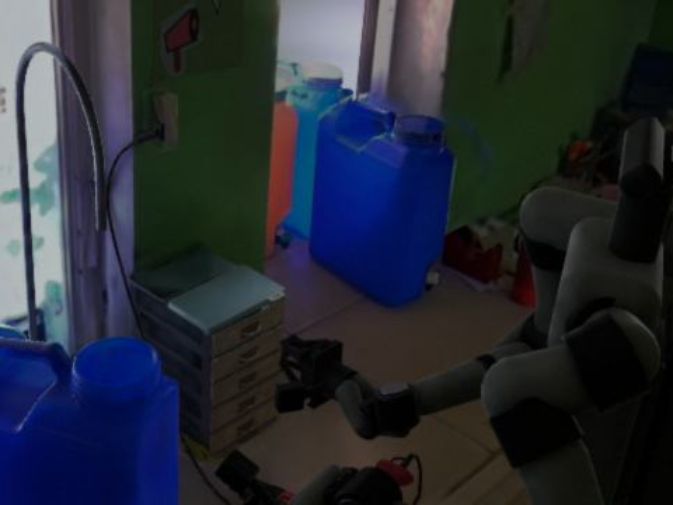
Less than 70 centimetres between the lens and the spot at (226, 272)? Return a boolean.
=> False
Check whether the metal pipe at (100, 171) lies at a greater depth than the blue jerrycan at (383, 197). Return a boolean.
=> False
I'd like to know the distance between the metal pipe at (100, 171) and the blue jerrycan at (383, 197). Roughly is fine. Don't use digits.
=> One hundred one centimetres.
